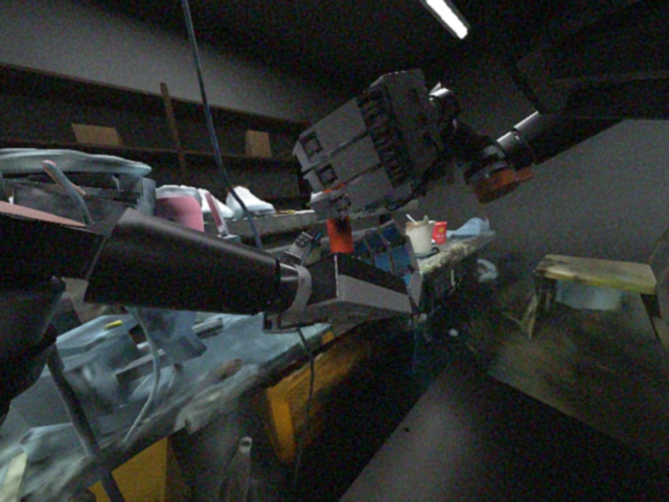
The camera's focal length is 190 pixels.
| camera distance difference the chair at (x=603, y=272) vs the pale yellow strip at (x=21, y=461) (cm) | 74.8 |
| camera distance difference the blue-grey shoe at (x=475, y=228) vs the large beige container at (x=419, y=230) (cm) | 26.2 |
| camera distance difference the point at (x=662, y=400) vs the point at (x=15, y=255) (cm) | 65.9 |
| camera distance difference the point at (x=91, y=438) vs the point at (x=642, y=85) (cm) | 3.0 |
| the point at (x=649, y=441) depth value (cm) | 61.3 |
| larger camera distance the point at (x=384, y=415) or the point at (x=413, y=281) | point at (x=384, y=415) |
